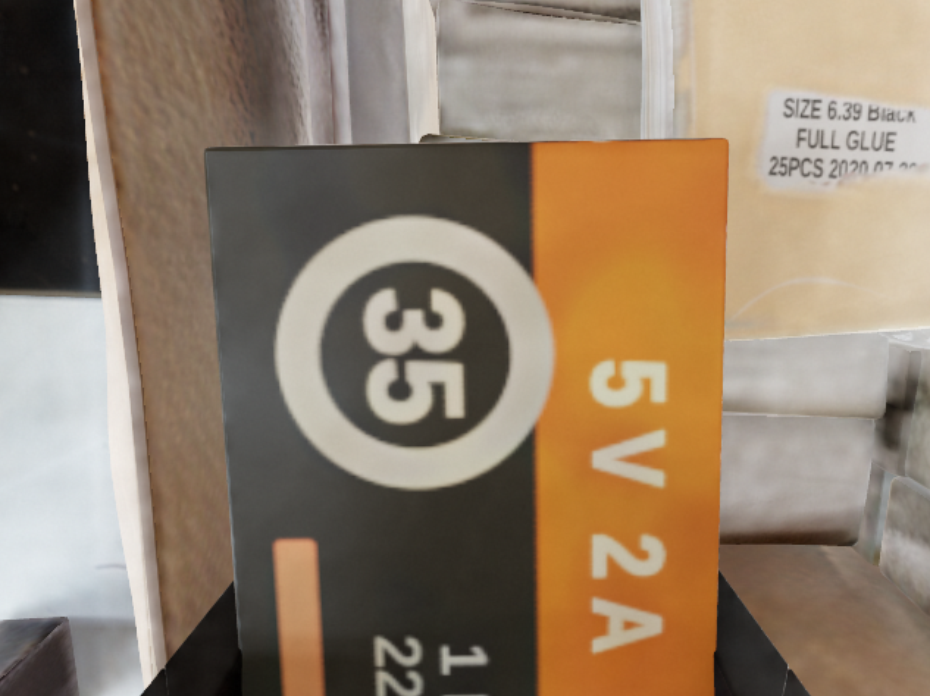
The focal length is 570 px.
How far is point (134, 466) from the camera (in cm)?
12.7
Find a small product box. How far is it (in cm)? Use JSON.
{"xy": [528, 579], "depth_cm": 8.9}
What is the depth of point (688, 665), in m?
0.091
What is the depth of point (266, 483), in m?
0.088
